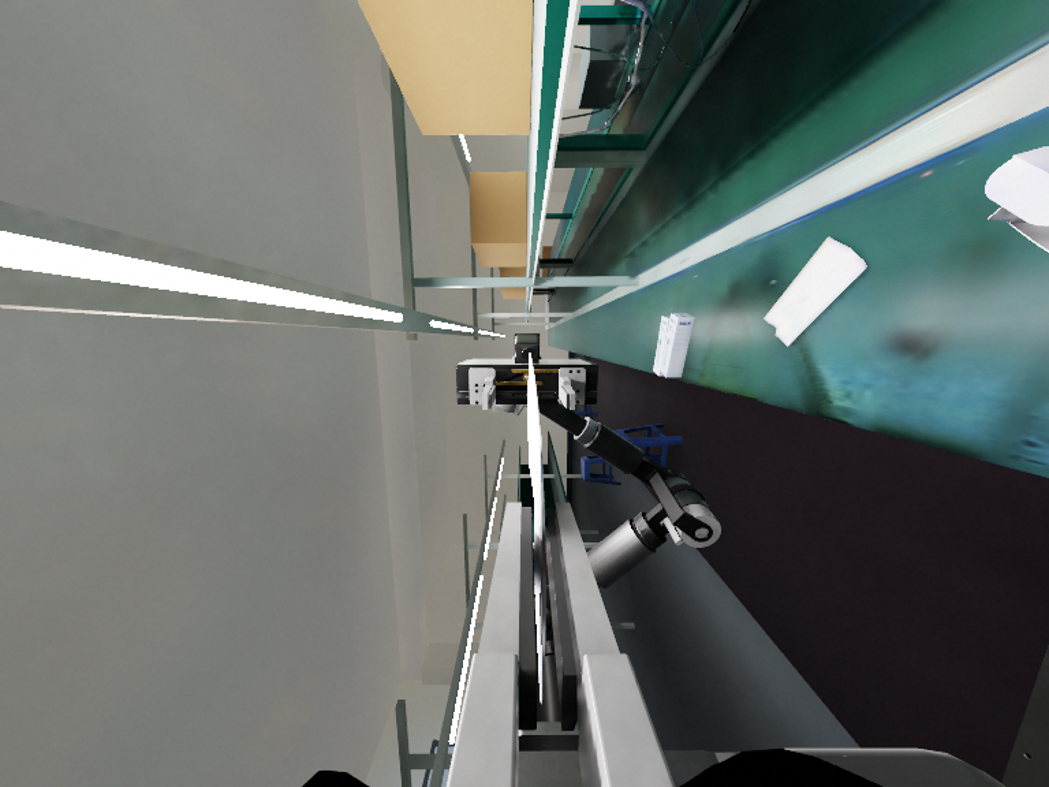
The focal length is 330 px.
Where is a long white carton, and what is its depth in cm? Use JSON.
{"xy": [682, 331], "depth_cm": 90.0}
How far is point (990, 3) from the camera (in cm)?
32.4
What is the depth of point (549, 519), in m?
0.088
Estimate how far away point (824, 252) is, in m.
0.497
